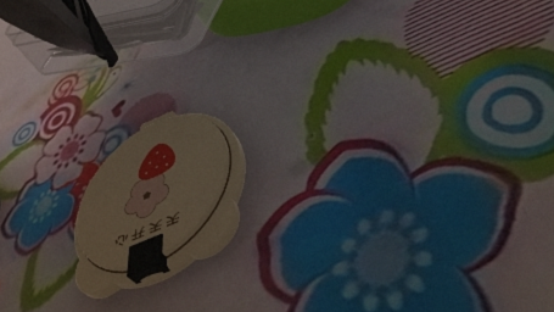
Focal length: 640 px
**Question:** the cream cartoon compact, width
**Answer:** About 77 mm

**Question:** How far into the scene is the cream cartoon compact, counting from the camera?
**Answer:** About 255 mm

